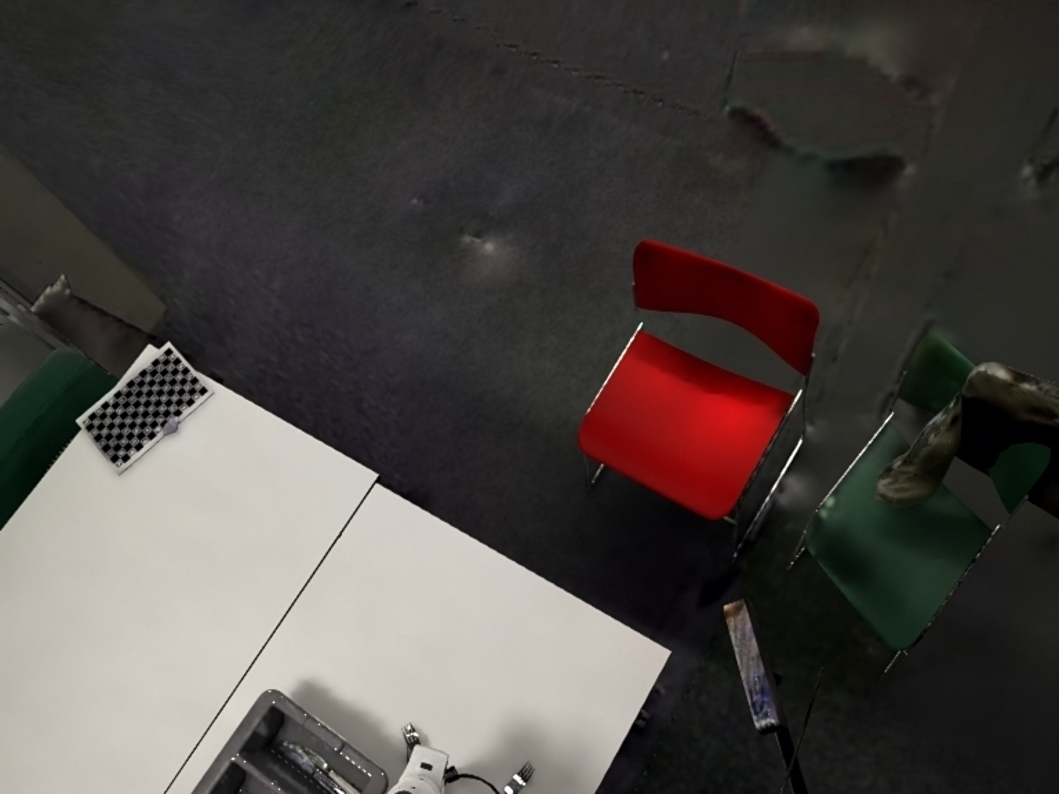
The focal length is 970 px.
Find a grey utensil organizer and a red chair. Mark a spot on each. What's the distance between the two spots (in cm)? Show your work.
Grey utensil organizer: at (255, 765), depth ≈ 187.5 cm
Red chair: at (673, 441), depth ≈ 241.0 cm
Offset in the image plane ≈ 107.5 cm
Depth offset = 241.0 − 187.5 = 53.5 cm
Total distance = √(offset in the image plane² + depth offset²) = √(107.5² + 53.5²) = 120.1 cm
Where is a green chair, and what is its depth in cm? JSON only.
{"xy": [892, 492], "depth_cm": 211.9}
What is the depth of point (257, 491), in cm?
222.7
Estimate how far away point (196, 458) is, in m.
2.292
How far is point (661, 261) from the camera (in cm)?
230.4
